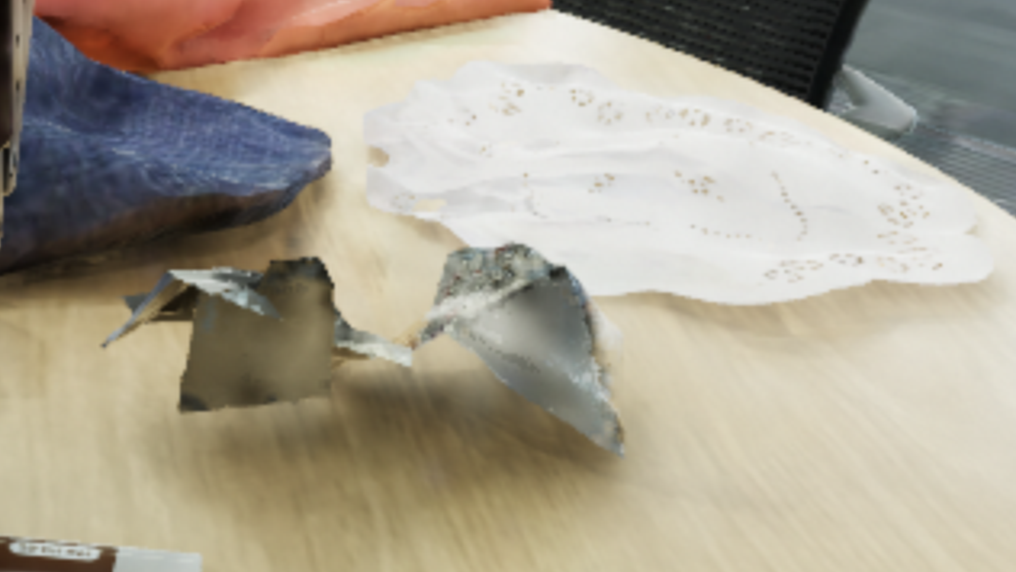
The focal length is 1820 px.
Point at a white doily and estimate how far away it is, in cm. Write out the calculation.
Pixel: (599, 252)
Endpoints: (363, 127), (986, 273)
Size in pixels = √((986 − 363)² + (273 − 127)²) = 640 px
Real size ≈ 21.2 cm
Distance from the camera = focal length × real size / size in pixels = 1820 × 21.2 / 640 = 60.3 cm
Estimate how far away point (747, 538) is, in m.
0.405
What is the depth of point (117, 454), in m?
0.403
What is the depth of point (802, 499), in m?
0.426
